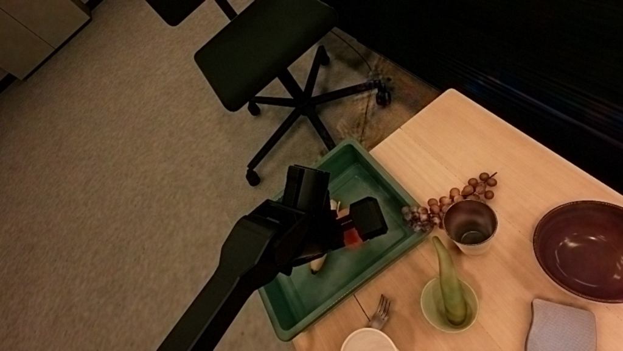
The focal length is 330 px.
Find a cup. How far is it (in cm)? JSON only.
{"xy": [476, 239], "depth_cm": 58.7}
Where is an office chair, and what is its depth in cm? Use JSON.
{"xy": [276, 32], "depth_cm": 112.9}
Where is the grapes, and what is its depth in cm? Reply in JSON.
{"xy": [437, 212], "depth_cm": 55.8}
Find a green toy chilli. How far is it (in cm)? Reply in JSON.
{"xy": [457, 309], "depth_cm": 49.7}
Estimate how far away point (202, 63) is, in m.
1.265
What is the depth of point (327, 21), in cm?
106.8
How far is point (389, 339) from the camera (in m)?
0.476
